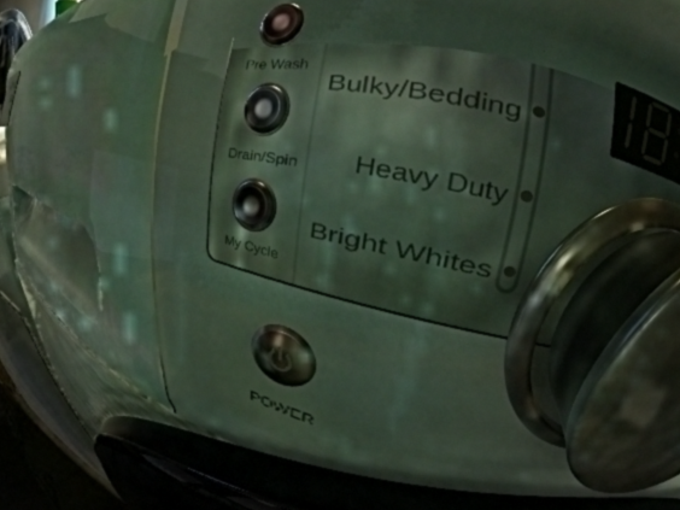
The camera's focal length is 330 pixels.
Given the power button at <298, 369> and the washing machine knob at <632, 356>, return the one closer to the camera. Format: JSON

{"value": "washing machine knob"}

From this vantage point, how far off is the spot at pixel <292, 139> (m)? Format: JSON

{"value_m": 0.06}

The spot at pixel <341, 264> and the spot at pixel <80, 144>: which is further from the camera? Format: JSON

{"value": "spot at pixel <80, 144>"}

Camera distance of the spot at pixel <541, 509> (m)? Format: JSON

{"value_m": 0.06}

